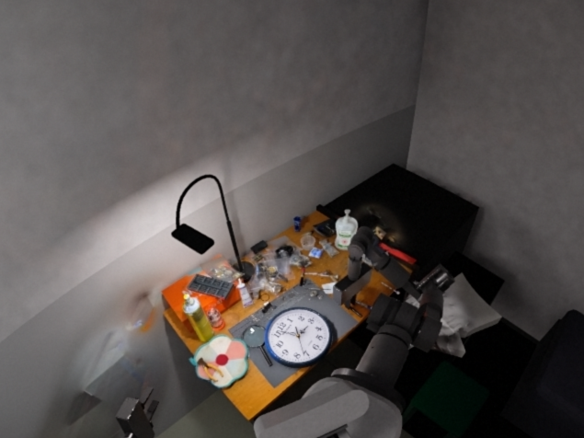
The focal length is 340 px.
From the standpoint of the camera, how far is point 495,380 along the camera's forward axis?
5.928 ft

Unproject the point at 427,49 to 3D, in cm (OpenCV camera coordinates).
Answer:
(76.6, -102.9, 175.0)

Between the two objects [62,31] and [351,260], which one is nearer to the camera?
[62,31]

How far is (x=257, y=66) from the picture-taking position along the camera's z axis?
3.810 feet

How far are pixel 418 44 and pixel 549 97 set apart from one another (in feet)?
2.62

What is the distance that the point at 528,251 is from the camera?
1.80m

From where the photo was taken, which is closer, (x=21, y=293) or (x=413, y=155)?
(x=21, y=293)

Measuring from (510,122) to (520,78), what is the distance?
10.43 inches

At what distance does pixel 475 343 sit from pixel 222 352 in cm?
181.4

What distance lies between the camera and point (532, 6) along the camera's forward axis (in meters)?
1.14

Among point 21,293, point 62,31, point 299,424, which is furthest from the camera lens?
point 21,293

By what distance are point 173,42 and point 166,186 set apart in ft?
1.60

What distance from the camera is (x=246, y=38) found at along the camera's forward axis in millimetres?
1071

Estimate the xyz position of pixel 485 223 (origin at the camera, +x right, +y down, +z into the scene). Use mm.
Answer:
(1264, 10, 1995)

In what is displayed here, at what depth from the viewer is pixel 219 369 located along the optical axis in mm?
1137

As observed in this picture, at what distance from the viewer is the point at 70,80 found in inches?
29.91

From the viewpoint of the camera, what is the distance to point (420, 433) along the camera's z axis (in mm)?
1637
